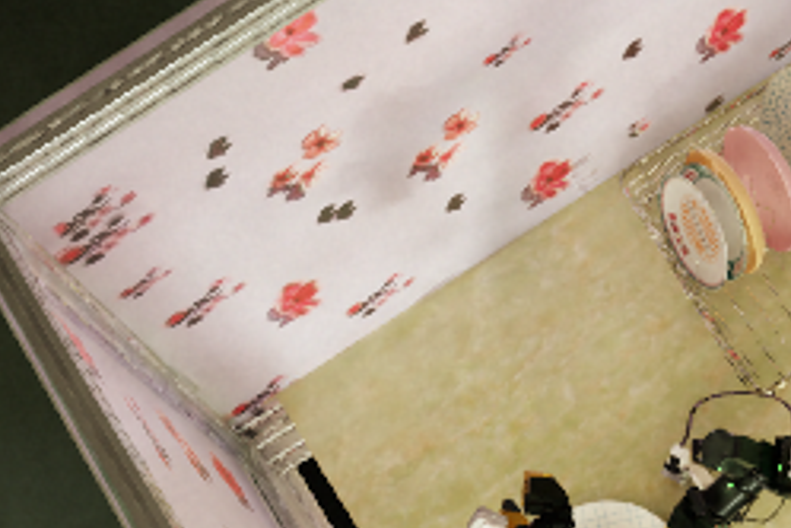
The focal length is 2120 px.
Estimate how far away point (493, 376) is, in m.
3.166
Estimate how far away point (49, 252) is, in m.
2.509
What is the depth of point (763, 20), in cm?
306.5
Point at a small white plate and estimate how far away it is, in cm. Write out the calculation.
Position in the image: (713, 259)
Edges: (674, 175), (712, 289)
Span in the image = √((712 - 674)² + (289 - 175)²) = 120 px
True span ≈ 17.6 cm
Depth = focal length × true span / span in the image = 2120 × 17.6 / 120 = 310.9 cm
